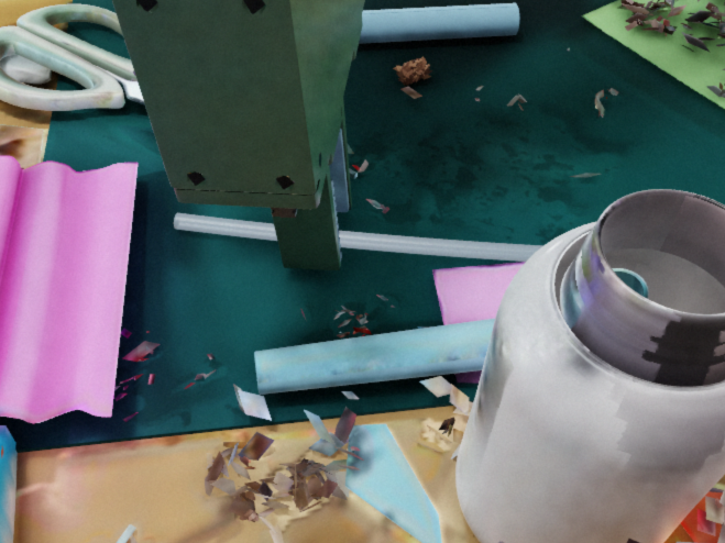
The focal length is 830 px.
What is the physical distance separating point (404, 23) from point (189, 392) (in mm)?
245

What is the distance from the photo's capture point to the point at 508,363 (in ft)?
0.706

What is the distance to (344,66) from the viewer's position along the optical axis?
271 millimetres

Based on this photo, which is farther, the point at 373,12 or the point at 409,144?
the point at 373,12

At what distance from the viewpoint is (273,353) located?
30.6 centimetres

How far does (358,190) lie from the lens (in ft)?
1.276

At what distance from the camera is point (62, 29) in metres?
0.471

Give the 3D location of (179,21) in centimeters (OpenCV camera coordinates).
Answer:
(-4.3, -5.9, 19.5)

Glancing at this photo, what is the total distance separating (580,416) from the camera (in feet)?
0.652

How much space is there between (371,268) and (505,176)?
89 mm

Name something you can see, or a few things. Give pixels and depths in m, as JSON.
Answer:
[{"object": "long light blue paper tube", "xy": [421, 344], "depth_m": 0.309}, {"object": "pale green handled scissors", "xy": [19, 39], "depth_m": 0.433}, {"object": "thin grey-white rod", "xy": [473, 250], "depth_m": 0.355}]

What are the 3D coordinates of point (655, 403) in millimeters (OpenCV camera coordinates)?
(68, 31, 191)

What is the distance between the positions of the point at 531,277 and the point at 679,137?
0.804ft

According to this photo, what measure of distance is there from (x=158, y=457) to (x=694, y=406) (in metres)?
0.190

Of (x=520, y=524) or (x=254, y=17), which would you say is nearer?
(x=254, y=17)

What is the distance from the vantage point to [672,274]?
246 millimetres

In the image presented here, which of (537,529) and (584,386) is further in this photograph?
(537,529)

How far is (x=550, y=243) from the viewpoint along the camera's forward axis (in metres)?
0.226
